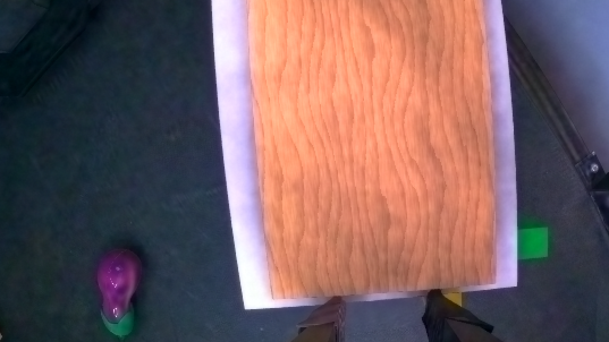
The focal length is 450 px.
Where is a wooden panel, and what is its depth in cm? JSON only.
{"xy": [346, 91], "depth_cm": 16.0}
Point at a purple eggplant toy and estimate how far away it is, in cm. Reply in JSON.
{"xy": [125, 273], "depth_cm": 32.8}
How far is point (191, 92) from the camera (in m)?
0.328
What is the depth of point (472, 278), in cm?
17.5
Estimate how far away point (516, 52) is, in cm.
32.3
